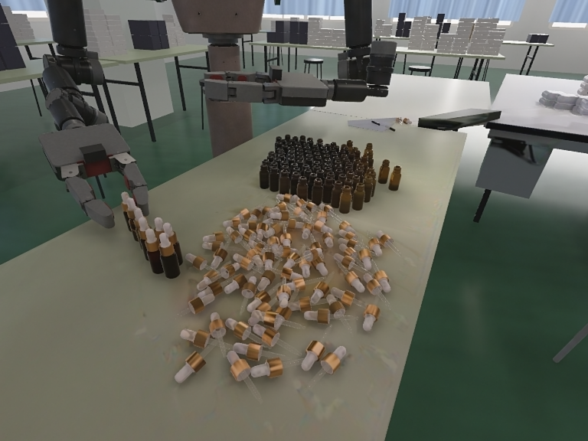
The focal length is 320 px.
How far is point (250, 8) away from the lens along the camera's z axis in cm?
89.7

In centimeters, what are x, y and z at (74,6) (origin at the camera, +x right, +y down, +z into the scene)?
(-59.0, -57.6, 85.4)

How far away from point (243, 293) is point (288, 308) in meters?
0.078

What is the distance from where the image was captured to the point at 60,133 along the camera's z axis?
0.668 m

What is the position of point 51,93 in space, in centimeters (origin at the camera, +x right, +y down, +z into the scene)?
(-58.6, -30.6, 76.7)

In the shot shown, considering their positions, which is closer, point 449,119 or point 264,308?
point 264,308

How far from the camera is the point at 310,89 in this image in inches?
27.41

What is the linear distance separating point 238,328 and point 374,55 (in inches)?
27.11

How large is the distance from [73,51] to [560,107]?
184.6 cm

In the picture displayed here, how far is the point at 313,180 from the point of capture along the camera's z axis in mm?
693

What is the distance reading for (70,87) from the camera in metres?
0.829

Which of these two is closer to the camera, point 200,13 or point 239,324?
point 239,324

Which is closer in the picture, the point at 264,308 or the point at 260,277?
the point at 264,308

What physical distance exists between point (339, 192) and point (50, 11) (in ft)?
2.996

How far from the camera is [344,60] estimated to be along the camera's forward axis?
98.8 centimetres

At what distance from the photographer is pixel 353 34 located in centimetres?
93.1

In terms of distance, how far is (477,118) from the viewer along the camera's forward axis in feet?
3.893
